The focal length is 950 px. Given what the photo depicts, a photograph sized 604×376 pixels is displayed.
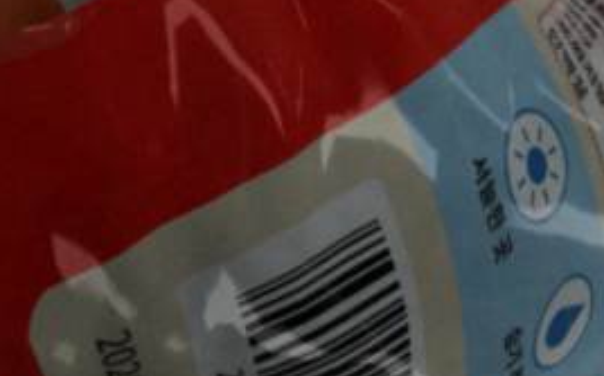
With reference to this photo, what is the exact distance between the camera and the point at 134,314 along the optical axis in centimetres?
7.9

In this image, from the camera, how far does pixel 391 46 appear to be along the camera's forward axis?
9.4cm

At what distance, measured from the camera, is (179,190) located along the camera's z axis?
0.079 meters

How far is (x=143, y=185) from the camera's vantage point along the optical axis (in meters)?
0.076

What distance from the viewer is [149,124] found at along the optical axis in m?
0.075

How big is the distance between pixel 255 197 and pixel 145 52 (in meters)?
0.016

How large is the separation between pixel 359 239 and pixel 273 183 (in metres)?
0.012

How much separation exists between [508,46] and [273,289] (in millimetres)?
44

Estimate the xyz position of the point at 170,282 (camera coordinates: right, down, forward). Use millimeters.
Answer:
(-11, 8, 81)

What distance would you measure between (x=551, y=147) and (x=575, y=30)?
0.023 metres

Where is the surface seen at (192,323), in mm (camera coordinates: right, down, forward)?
(-9, 12, 84)

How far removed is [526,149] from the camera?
0.109 m

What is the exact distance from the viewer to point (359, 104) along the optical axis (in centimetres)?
9.1

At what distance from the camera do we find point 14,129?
0.067 m

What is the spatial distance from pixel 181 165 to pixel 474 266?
0.039m

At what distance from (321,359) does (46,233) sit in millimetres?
32

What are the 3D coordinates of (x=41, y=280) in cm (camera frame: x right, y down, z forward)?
(-1.9, 0.7, 7.3)

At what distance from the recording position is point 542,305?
115 millimetres
